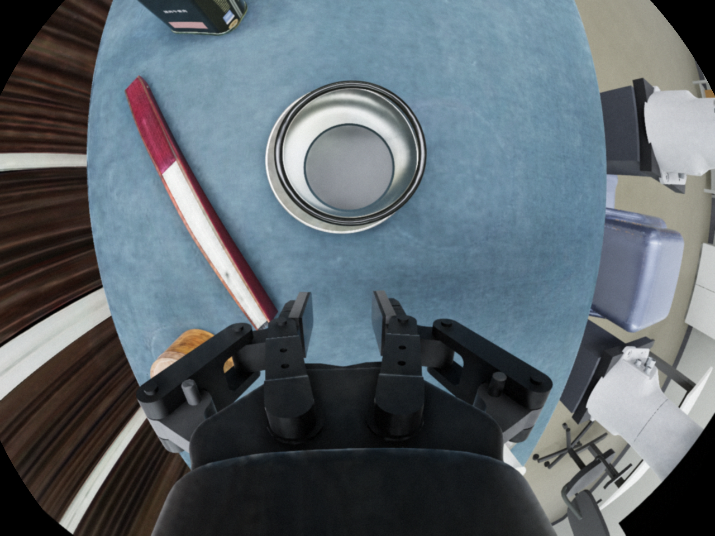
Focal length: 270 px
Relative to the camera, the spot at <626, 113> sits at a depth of 250 mm.
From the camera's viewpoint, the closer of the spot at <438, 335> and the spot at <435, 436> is the spot at <435, 436>.
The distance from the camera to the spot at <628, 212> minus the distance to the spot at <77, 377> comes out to 70 mm.
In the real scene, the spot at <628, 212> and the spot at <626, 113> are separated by 219 mm, point to point.
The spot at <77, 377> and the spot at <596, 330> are 1106 mm apart.
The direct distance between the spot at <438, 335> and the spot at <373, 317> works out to 51 mm.
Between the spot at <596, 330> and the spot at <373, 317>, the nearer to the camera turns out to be the spot at <373, 317>.
